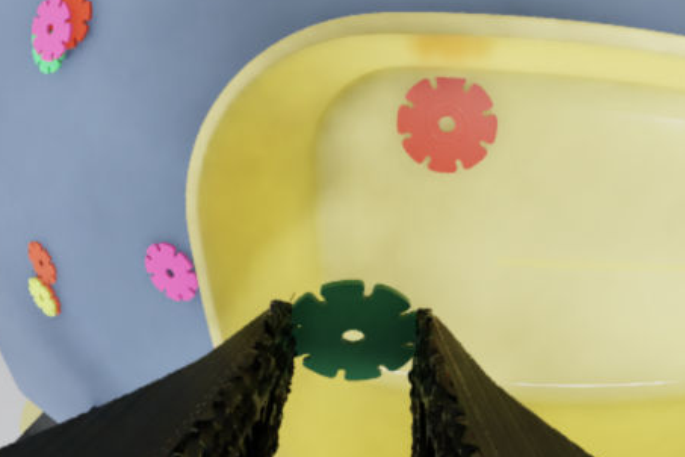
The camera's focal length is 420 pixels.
From the wrist camera view, how far is the pink snowflake block near (53, 52) from the fingertips, in centimeters? Leave out the unit.
Answer: 19.3
